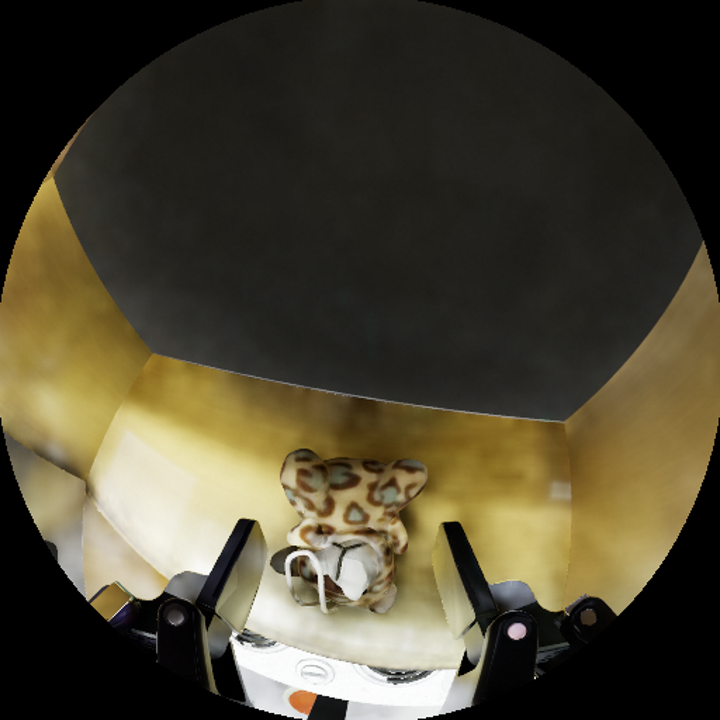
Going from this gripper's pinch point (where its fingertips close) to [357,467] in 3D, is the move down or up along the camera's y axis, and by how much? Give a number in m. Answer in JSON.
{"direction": "up", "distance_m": 0.024}

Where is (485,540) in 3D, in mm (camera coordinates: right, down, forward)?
(55, 79, 80)

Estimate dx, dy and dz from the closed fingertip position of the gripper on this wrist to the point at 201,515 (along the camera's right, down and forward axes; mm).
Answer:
(-75, 15, 17)

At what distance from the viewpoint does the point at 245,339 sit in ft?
0.38

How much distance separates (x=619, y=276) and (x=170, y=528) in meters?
0.22

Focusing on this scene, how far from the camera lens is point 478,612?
3.2cm

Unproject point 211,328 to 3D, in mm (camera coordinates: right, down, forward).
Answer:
(-77, -16, 114)

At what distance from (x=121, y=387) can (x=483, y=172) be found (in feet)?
0.80

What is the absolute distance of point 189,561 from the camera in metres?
0.07

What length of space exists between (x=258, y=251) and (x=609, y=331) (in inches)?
5.08

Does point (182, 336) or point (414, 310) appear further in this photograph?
point (182, 336)

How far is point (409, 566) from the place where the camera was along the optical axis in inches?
3.07

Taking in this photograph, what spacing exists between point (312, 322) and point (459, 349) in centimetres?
5.6

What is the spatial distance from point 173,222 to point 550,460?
0.20 m

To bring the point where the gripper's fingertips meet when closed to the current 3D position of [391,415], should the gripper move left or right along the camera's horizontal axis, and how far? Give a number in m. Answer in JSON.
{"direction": "right", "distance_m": 0.020}

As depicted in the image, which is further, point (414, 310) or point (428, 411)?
point (428, 411)

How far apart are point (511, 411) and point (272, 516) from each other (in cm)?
12.8

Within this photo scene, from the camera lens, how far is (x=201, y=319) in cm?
11.0

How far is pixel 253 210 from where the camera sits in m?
0.06

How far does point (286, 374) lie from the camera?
13.2 cm

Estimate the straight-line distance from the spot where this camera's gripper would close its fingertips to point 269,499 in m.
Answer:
0.04

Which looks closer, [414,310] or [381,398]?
[414,310]

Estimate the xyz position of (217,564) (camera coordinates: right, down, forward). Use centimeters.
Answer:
(-3.9, 5.5, 4.4)

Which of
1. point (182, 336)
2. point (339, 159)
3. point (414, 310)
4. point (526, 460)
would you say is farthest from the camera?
point (182, 336)

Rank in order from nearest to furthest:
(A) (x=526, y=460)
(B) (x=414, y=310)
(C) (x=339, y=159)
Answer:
(C) (x=339, y=159)
(B) (x=414, y=310)
(A) (x=526, y=460)

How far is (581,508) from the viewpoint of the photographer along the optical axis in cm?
7.2

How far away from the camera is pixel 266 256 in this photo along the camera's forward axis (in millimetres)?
74
